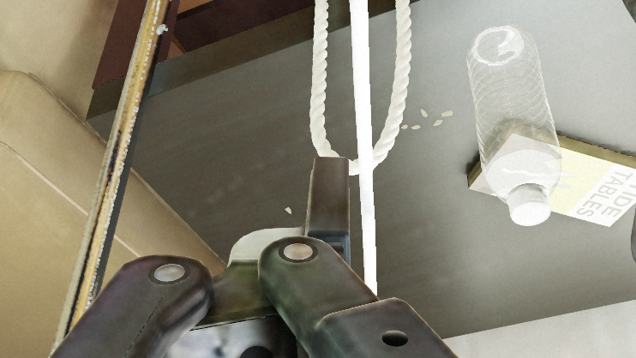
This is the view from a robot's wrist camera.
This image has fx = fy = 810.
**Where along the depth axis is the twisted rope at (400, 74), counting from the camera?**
Close to 66 centimetres.

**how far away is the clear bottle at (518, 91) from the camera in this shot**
It's about 65 centimetres away.

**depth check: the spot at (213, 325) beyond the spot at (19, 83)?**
No

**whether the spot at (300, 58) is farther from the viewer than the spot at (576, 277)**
No

